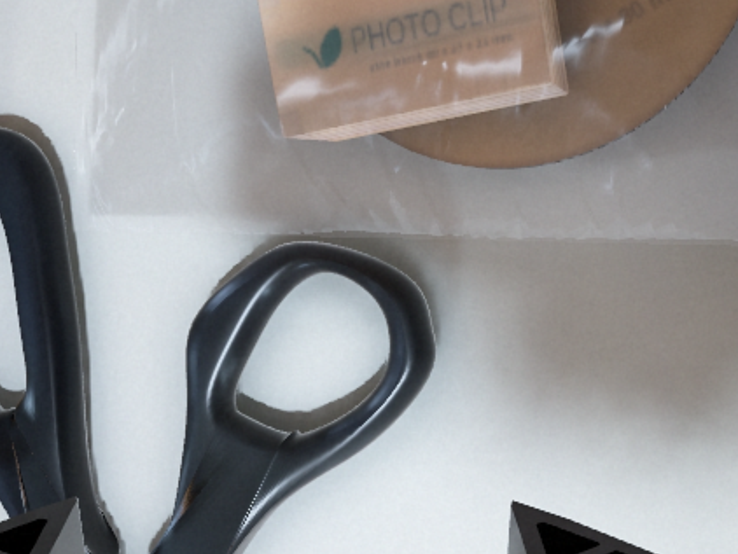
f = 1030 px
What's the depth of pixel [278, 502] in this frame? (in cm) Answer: approx. 18.2 centimeters
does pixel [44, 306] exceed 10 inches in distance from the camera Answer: no
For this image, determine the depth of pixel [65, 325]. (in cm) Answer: approx. 19.5 centimeters
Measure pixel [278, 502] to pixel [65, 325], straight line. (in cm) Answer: approx. 5.4 centimeters
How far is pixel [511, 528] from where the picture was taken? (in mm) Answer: approx. 84 millimeters
